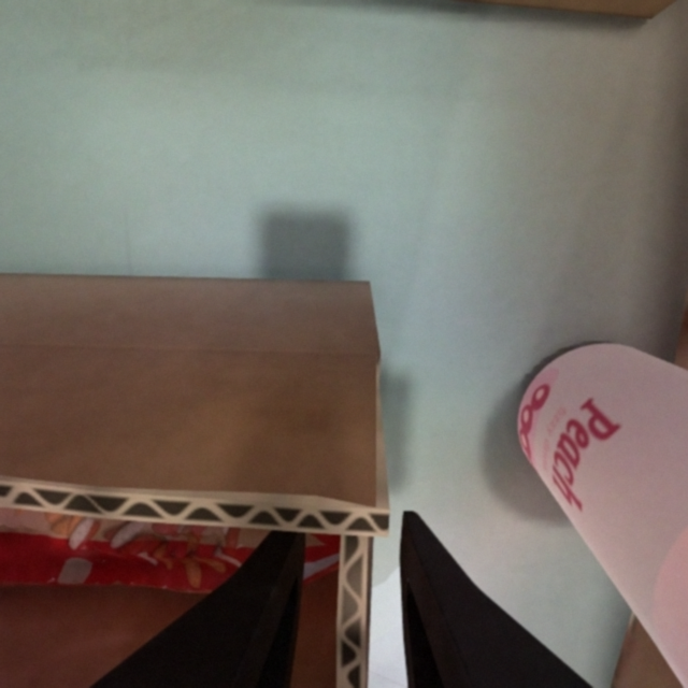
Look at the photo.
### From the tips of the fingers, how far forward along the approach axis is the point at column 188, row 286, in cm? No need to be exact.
Looks like 11cm.

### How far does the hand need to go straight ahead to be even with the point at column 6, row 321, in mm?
Around 29mm forward.

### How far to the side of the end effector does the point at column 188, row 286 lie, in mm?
That's 74mm to the left.

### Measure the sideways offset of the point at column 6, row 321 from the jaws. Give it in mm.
I'd say 93mm to the left.

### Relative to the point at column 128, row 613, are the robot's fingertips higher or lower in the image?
In the image, the robot's fingertips appear higher than the point at column 128, row 613.

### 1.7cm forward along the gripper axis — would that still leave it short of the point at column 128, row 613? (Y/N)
Y

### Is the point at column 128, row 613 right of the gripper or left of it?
Confirmed: left.

